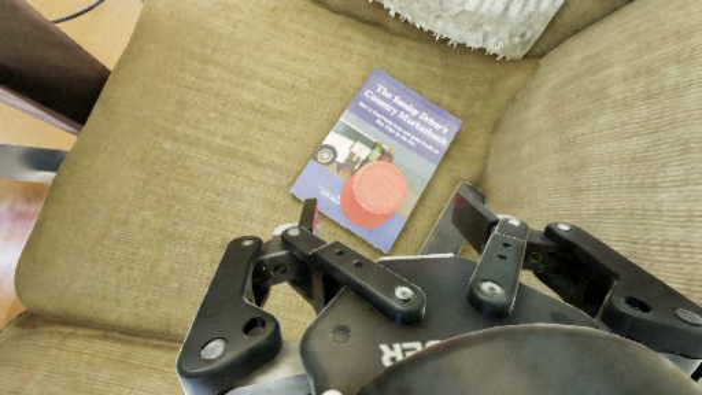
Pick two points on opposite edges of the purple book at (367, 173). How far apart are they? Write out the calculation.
Real size ≈ 22.7 cm
Opposite edges: (337, 223), (418, 94)
Size in pixels = √((418 − 337)² + (223 − 94)²) = 152 px
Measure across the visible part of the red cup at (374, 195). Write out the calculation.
Real size ≈ 5.7 cm
Opposite edges: (353, 174), (392, 213)
Size in pixels = √((392 − 353)² + (213 − 174)²) = 55 px
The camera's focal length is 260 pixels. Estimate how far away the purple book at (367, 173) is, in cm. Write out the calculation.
Depth = focal length × real size ÷ size in pixels = 260 × 22.7 ÷ 152 = 38.8 cm
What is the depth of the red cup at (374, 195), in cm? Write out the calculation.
Depth = focal length × real size ÷ size in pixels = 260 × 5.7 ÷ 55 = 26.9 cm
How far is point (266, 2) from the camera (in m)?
0.402
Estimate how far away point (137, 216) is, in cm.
31.0
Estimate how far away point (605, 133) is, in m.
0.228
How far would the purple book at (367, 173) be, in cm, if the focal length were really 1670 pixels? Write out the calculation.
Depth = focal length × real size ÷ size in pixels = 1670 × 22.7 ÷ 152 = 249.4 cm
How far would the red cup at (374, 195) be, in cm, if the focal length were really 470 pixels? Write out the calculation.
Depth = focal length × real size ÷ size in pixels = 470 × 5.7 ÷ 55 = 48.7 cm
